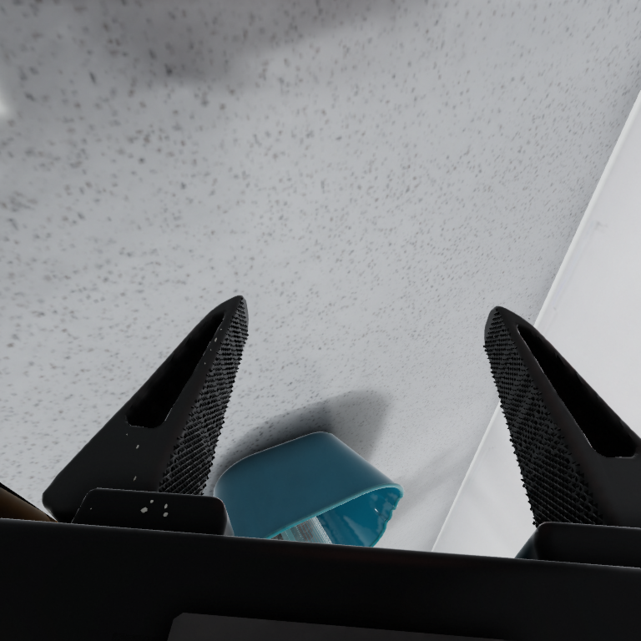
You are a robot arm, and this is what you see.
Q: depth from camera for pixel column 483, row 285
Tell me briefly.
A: 41.0 centimetres.
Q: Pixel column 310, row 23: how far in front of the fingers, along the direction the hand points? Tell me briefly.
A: About 13.7 centimetres, forward only.
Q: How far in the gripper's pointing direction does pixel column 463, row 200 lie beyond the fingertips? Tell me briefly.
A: Looks like 21.4 centimetres.
